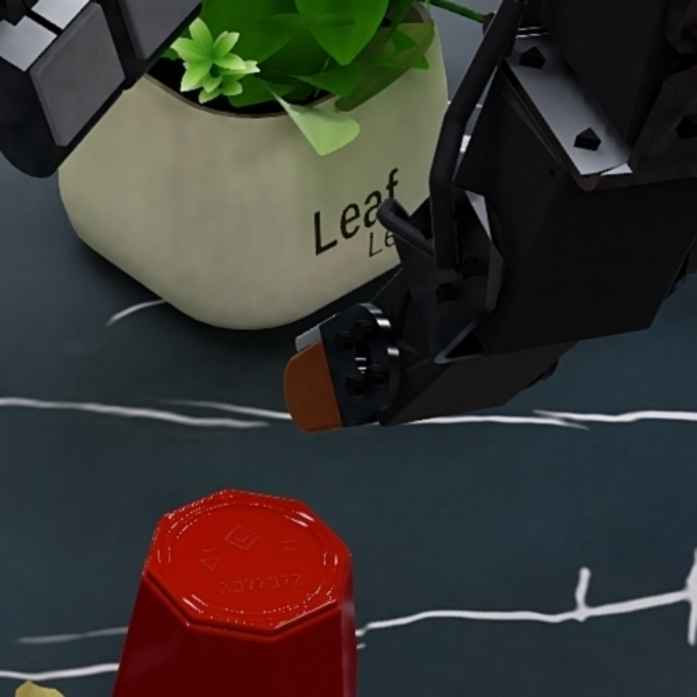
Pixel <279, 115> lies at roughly 69.9 centimeters from the camera.
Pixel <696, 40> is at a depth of 34.4 centimeters.
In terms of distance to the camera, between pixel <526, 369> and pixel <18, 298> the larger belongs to pixel <18, 298>.
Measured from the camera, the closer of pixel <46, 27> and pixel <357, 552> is pixel <46, 27>.
